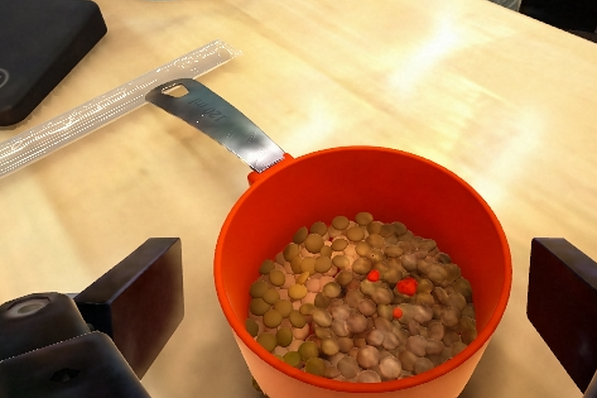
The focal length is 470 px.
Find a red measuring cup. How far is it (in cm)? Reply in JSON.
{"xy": [420, 204], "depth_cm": 15.1}
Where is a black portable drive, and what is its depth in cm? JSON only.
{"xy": [4, 62], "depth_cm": 22.4}
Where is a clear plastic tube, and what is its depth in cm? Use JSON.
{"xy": [102, 105], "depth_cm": 20.3}
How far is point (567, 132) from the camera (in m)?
0.204
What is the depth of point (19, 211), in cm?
17.5
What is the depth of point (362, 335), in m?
0.133
